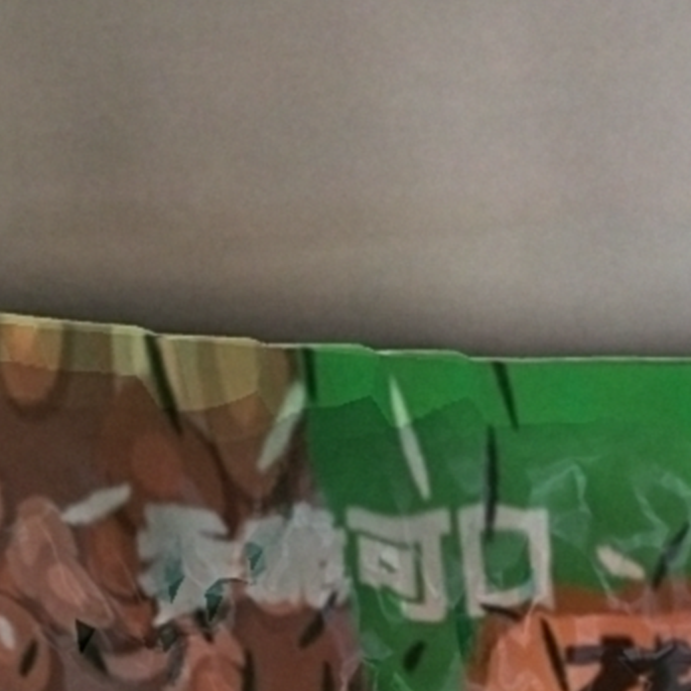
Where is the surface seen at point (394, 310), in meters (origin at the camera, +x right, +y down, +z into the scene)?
(0.009, -0.006, 0.205)

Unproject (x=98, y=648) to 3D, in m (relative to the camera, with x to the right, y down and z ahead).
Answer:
(-0.040, 0.049, 0.184)

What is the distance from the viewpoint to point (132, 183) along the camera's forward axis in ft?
0.688

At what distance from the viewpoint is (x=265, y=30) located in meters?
0.206

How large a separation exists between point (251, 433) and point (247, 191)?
0.162 feet

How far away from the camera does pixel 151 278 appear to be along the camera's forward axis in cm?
21.0

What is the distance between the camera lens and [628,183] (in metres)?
0.199

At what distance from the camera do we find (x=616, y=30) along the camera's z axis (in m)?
0.198

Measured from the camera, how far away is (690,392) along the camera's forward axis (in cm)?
18.0

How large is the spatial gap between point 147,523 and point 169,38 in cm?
8.6

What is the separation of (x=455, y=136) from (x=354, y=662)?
0.301ft

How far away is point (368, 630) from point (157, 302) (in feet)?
0.238

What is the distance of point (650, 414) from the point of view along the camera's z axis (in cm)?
17.8

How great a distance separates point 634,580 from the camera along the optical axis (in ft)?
0.564

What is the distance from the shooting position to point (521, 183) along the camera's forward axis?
0.659ft

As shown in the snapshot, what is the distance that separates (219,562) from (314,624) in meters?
0.018

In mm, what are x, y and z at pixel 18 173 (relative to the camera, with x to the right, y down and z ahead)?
(-57, -30, 212)
